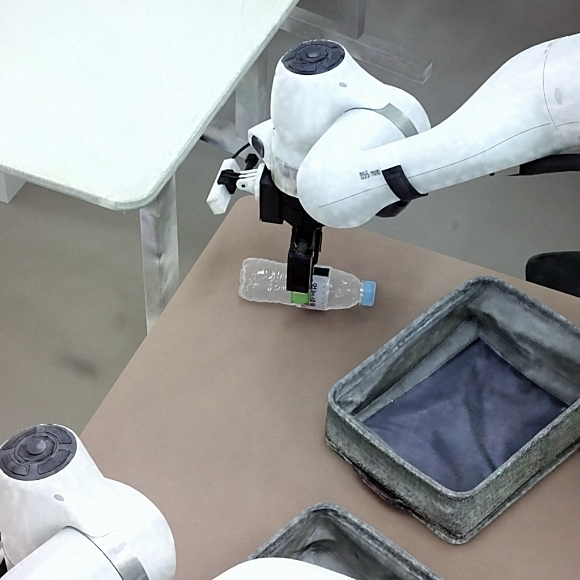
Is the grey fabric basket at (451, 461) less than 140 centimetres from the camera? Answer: no
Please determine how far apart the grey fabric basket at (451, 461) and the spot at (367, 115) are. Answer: 42 centimetres
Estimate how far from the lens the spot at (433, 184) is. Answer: 162 centimetres
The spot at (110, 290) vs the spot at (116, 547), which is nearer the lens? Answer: the spot at (116, 547)
